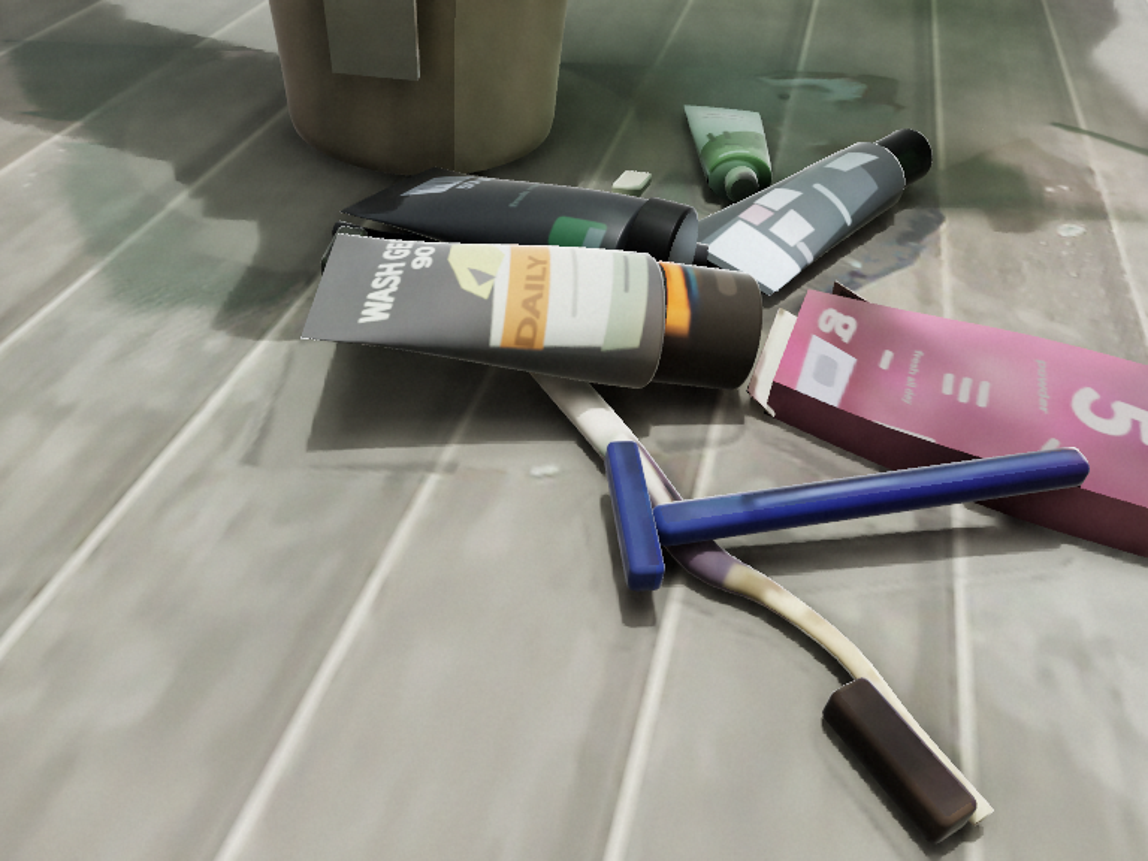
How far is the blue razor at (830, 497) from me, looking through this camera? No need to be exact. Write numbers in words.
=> nine inches
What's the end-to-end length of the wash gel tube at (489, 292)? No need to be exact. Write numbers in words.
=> three inches
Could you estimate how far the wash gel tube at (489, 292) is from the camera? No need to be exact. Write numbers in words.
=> nine inches
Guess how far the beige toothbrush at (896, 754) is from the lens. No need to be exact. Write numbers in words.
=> seven inches
